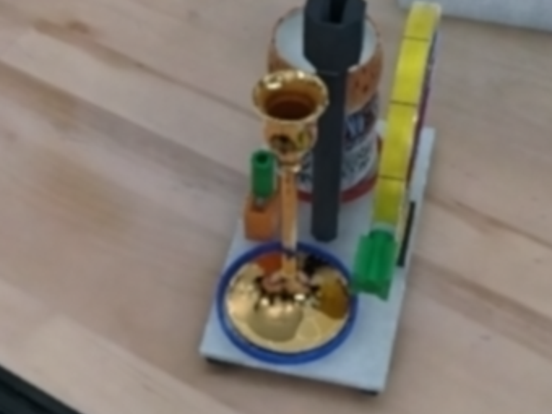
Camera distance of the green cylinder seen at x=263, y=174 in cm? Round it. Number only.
61
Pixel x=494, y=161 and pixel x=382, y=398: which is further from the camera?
pixel x=494, y=161
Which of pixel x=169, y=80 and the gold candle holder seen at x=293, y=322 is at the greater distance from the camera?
pixel x=169, y=80
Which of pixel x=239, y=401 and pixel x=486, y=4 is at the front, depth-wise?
pixel x=239, y=401
